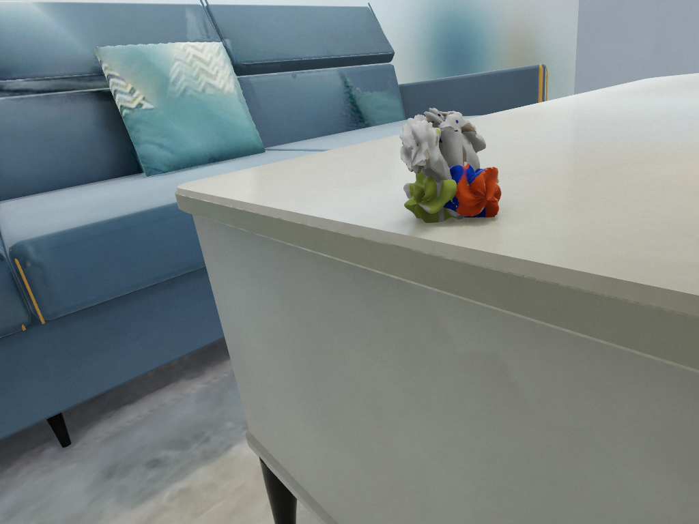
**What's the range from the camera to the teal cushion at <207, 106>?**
131 cm from the camera.

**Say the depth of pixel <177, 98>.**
Looks like 126 cm.

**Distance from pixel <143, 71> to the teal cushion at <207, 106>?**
roughly 18 cm

